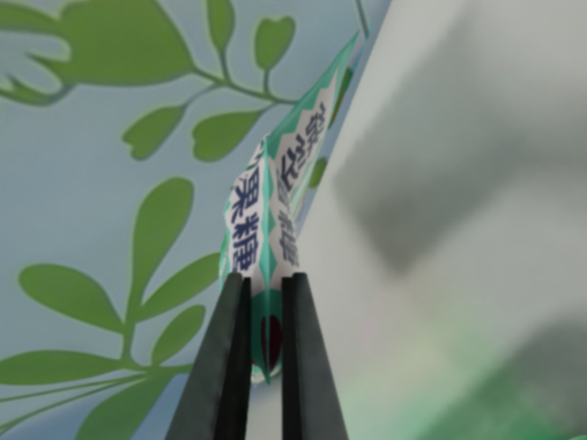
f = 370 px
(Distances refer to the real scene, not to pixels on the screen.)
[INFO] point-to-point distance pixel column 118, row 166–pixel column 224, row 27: 4 inches
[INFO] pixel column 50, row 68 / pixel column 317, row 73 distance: 6 inches
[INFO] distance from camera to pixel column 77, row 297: 9 inches
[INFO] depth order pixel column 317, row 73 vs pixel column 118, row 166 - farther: pixel column 317, row 73
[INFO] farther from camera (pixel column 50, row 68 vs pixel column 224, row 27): pixel column 224, row 27
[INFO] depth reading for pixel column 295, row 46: 8 inches
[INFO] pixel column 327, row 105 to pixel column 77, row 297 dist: 8 inches
